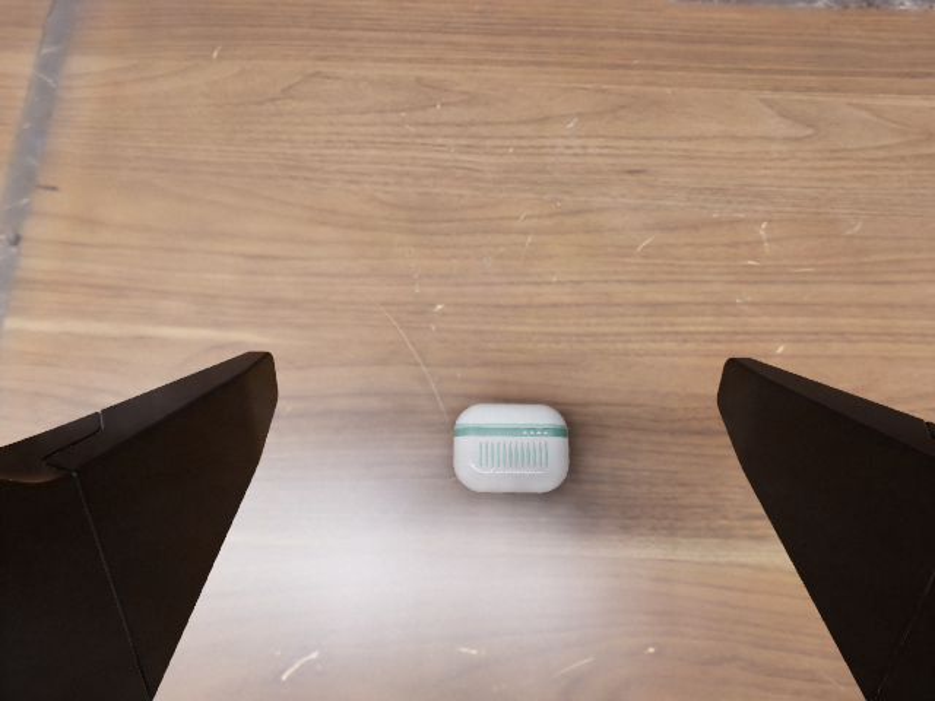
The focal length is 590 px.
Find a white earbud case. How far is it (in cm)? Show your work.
Pixel: (528, 462)
Edges: (454, 447), (568, 447)
Apparent span = 568 - 454 = 114 px
Actual span: about 5.8 cm
Depth = focal length * actual span / apparent span = 590 * 5.8 / 114 = 30.0 cm
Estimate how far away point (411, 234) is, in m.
0.342
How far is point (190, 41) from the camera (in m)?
0.366
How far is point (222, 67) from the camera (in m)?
0.362
